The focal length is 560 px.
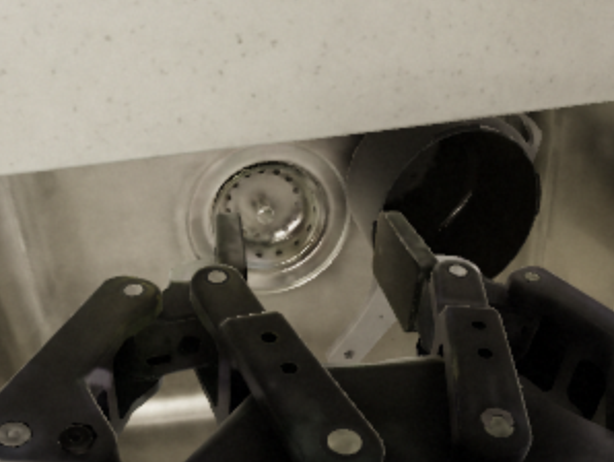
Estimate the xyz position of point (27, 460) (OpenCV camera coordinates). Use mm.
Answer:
(-38, 35, 69)

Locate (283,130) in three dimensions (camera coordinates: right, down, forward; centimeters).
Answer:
(-0.9, -3.7, 20.4)

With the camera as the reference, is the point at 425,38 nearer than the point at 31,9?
No

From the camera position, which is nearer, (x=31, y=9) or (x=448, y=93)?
(x=31, y=9)

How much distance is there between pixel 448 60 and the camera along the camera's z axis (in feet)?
0.682

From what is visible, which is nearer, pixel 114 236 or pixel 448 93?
pixel 448 93

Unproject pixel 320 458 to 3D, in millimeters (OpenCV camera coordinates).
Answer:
(2, 32, 73)

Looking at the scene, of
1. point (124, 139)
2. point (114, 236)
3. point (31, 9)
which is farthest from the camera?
point (114, 236)

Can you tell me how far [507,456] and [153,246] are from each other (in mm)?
330

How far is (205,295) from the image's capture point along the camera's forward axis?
0.115 meters

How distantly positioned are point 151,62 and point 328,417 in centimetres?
14.5

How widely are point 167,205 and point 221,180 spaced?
4.0 cm

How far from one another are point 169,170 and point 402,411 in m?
0.292

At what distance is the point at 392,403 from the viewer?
94mm

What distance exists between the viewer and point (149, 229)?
0.370 m

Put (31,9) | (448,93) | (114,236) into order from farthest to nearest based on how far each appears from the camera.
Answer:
(114,236) > (448,93) > (31,9)

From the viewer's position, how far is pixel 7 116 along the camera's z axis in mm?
177

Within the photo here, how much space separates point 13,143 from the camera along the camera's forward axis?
182mm

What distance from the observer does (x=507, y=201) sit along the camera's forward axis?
370 mm

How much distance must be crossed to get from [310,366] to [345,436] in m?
0.017

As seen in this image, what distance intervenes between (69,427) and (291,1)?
159 mm

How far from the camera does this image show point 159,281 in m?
0.389

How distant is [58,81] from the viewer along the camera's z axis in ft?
0.580
